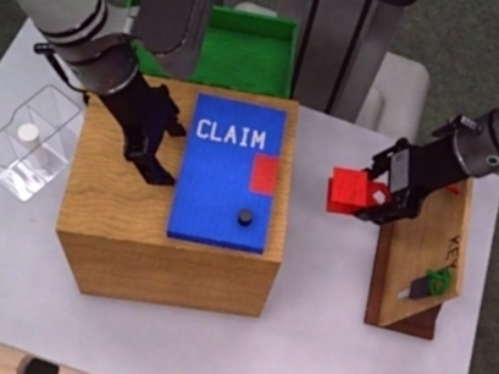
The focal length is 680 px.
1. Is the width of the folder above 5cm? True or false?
True
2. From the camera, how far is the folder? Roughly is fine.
Approximately 76cm
